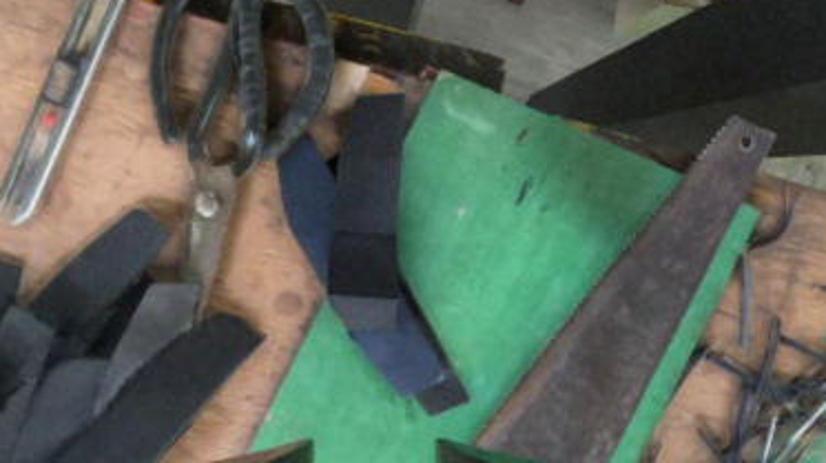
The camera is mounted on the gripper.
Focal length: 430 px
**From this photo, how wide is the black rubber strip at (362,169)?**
About 40 millimetres across.

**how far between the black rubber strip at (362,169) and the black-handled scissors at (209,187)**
I'd say 95 millimetres.

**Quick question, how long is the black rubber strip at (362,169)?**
That's around 143 millimetres.

